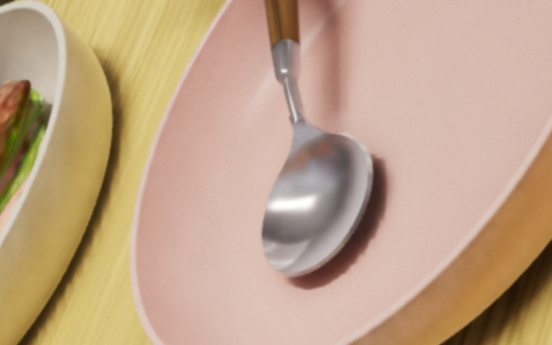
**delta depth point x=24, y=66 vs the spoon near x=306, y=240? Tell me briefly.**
The difference in camera distance, point x=24, y=66 minus the spoon near x=306, y=240, is 237mm.

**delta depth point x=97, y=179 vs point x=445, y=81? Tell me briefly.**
The difference in camera distance, point x=97, y=179 minus point x=445, y=81, is 139mm.

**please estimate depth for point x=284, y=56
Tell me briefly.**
From where the picture was taken, point x=284, y=56 is about 565mm away.

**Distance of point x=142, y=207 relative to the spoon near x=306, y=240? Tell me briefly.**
Measured in 3D, the distance from the spoon near x=306, y=240 to point x=142, y=207 is 67mm.

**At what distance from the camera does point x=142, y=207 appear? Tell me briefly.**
Measured from the camera, point x=142, y=207 is 586mm away.

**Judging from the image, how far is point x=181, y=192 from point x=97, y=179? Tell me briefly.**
The distance from point x=181, y=192 to point x=97, y=179 is 90mm.

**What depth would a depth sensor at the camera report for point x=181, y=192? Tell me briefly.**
Measured from the camera, point x=181, y=192 is 598mm away.

